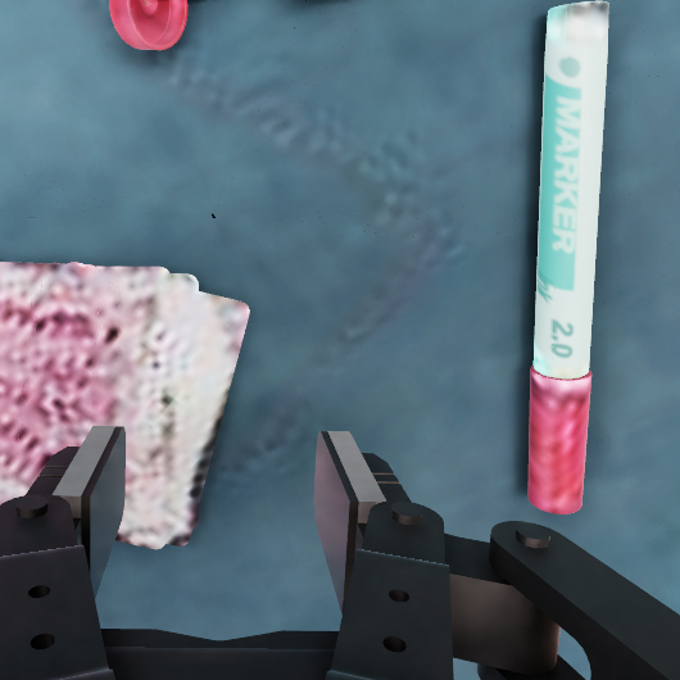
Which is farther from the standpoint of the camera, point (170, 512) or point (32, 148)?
point (170, 512)

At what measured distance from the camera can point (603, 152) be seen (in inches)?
8.02

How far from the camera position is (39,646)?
70mm

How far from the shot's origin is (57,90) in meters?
0.172

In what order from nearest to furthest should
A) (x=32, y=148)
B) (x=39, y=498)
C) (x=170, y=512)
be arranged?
1. (x=39, y=498)
2. (x=32, y=148)
3. (x=170, y=512)

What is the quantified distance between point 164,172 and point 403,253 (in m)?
0.075

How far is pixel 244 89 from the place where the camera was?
18.1cm

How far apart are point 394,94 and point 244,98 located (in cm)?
4.3

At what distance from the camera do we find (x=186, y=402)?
20.6 cm

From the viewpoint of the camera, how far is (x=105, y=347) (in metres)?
0.196

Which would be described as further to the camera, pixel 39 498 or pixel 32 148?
pixel 32 148

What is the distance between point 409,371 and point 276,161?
0.078 metres

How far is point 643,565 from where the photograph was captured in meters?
0.254

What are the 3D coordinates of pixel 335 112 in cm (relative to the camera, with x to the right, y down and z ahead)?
(-0.2, -6.5, 18.7)

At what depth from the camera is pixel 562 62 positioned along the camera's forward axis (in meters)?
0.181

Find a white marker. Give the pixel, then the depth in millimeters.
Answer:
[571,238], 194 millimeters

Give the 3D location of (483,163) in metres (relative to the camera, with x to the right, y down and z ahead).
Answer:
(0.041, -0.052, 0.199)
